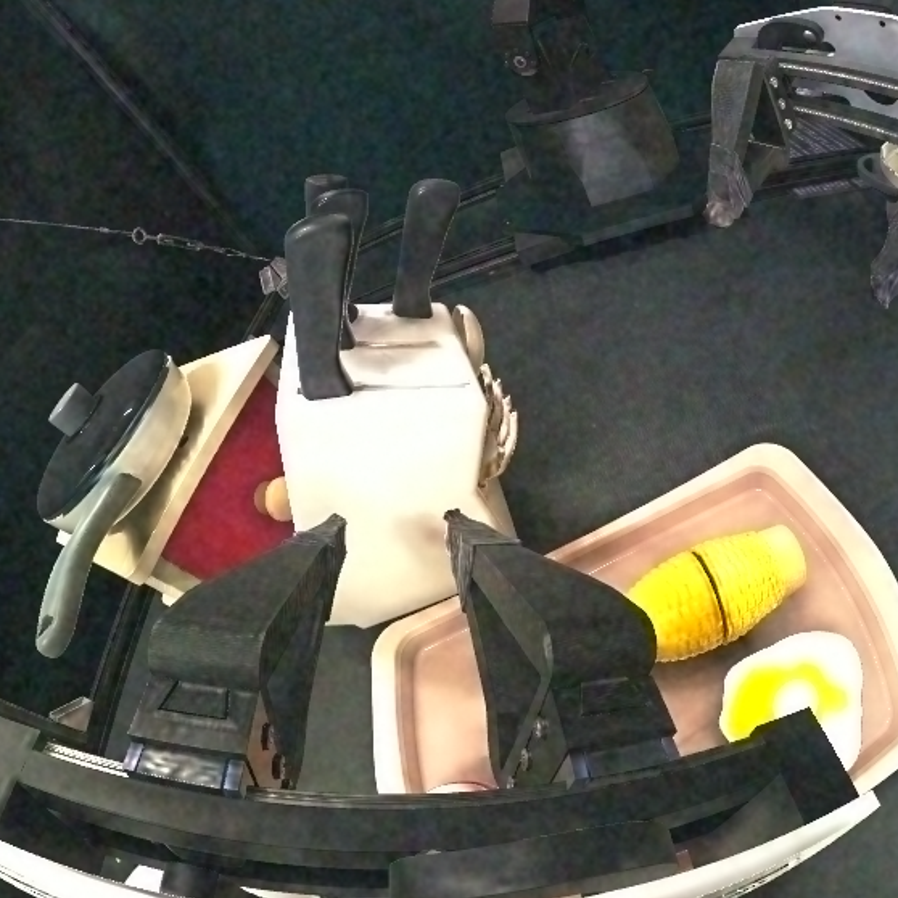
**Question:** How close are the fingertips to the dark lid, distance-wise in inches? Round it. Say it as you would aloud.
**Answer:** Seven inches

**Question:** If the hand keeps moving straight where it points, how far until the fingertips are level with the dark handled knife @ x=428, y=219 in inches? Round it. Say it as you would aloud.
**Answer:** Two inches

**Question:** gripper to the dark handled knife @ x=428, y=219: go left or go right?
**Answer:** Right

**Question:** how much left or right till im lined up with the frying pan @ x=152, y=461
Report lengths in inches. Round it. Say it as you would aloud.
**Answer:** Left by four inches

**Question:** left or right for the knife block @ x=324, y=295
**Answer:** Left

